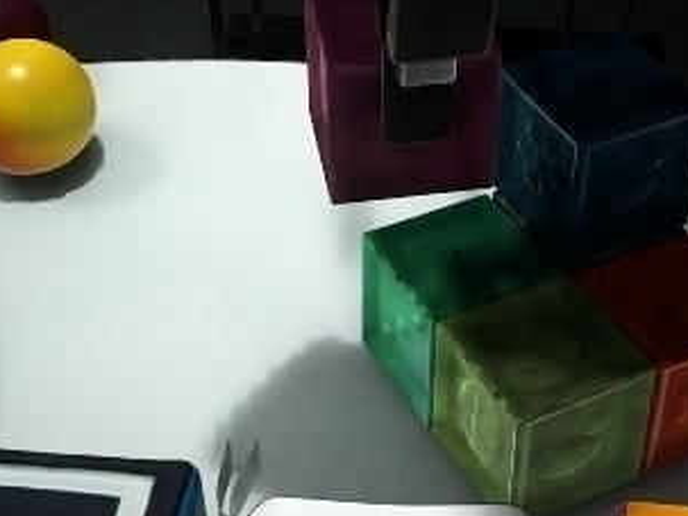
Q: The red-orange building block @ 684,333 or the yellow fruit @ 7,82: which one is nearer the camera?
A: red-orange building block
Q: Point 559,21 or the blue building block @ 607,139: which one is nearer the camera?
A: blue building block @ 607,139
Q: Point 32,514 or point 264,237: which one is nearer the camera?
A: point 32,514
